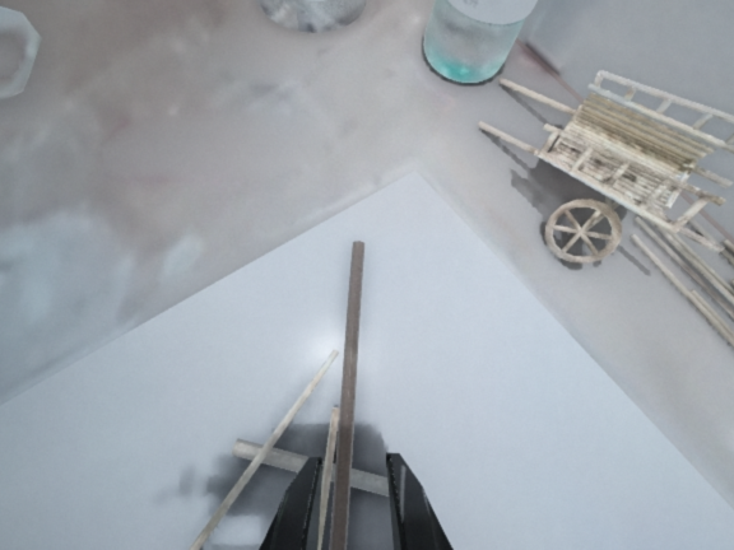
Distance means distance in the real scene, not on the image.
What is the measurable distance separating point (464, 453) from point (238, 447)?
0.108 metres

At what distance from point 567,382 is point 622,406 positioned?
0.100 feet

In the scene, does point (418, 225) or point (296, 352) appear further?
point (418, 225)

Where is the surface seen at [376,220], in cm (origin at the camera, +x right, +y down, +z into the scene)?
(0.5, -3.2, 18.5)

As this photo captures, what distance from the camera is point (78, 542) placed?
125 millimetres

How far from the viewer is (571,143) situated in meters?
0.192

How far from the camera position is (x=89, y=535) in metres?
0.126

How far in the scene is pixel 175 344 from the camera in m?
0.152

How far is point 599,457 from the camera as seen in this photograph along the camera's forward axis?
0.159 meters

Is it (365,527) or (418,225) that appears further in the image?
(418,225)

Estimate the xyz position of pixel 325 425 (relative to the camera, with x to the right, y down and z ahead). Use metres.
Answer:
(-0.021, 0.075, 0.149)

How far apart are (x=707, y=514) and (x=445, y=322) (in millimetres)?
155

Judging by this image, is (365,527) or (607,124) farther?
(607,124)

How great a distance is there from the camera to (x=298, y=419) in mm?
148

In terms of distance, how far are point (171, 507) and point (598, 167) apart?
0.920ft

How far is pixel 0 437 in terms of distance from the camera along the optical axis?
13.2 cm

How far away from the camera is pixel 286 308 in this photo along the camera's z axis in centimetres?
16.4
